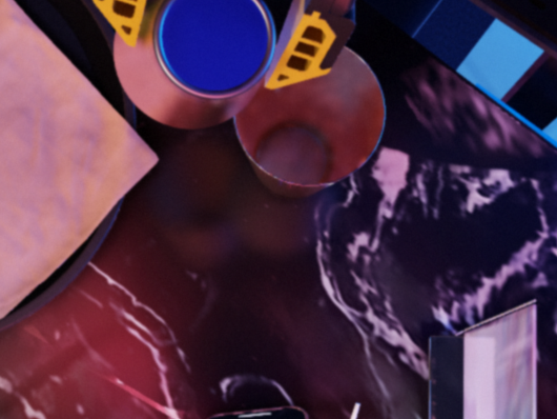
**Question:** Is the distance from the camera to point (163, 94) smaller than the distance from the camera to point (530, 147)?
**Answer:** Yes

**Question:** In terms of depth, which comes first from the camera: point (309, 164) or point (222, 38)?
**Answer:** Point (222, 38)

**Question:** Tell me how far it is between point (441, 178) and point (163, 94). No need to be exact. Say it as you would aloud.
**Answer:** Fourteen inches

**Question:** What's the straight distance from point (26, 102) over to point (222, 38)? No need to be exact. Say it as you would aloud.
**Answer:** Fifteen inches

**Question:** please estimate depth for point (441, 178)
No need to be exact. Say it as you would aloud.
**Answer:** Forty inches

**Question:** How far off is point (172, 368) from whoever took this picture? No need to be exact. Say it as you would aloud.
**Answer:** Thirty-nine inches

**Question:** For this image, determine the depth of point (26, 102). No need to be exact. Say it as you would aloud.
**Answer:** Forty inches

